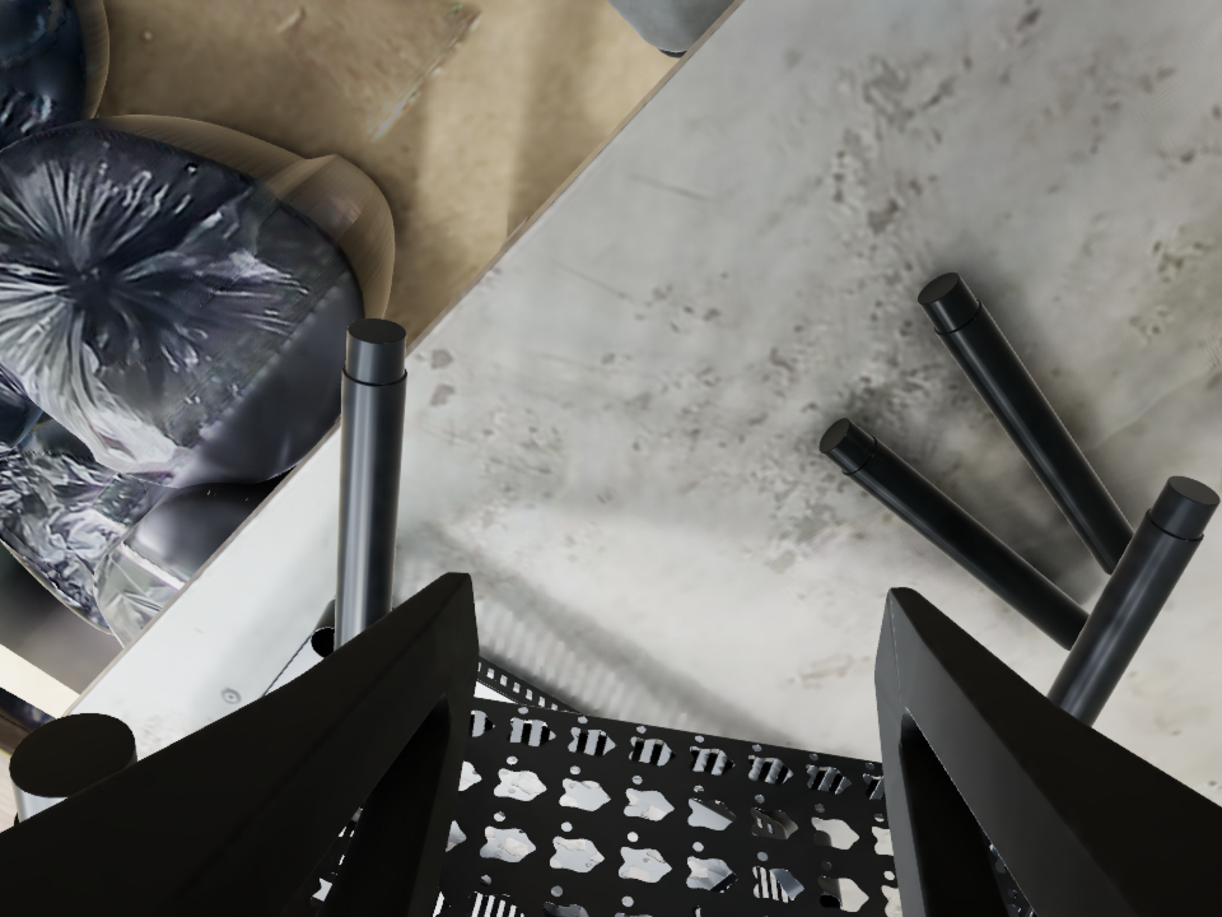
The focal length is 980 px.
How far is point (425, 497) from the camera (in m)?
0.37
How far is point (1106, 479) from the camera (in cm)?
36.6
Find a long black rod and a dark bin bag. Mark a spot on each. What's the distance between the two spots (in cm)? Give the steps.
Long black rod: pixel (859, 466), depth ~ 34.5 cm
Dark bin bag: pixel (87, 242), depth ~ 83.2 cm
Gap across the image ~ 60.2 cm
Depth gap = 83.2 - 34.5 = 48.7 cm
Distance = sqrt(gap across the image**2 + depth gap**2) = sqrt(60.2**2 + 48.7**2) = 77.4 cm
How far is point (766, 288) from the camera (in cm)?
32.9
